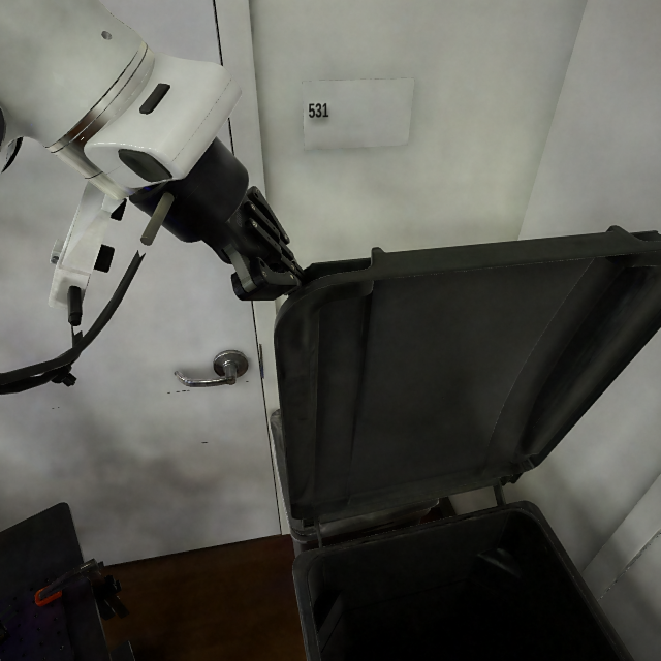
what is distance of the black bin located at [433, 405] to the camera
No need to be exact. 61 cm.
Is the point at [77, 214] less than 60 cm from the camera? Yep.
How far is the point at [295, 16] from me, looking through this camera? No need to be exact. 71 cm.
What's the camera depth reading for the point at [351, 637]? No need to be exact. 103 cm.
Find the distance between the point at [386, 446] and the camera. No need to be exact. 67 cm.
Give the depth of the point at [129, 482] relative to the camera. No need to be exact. 132 cm.
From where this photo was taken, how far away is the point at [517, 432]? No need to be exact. 76 cm.
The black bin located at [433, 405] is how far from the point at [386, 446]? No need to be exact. 11 cm.
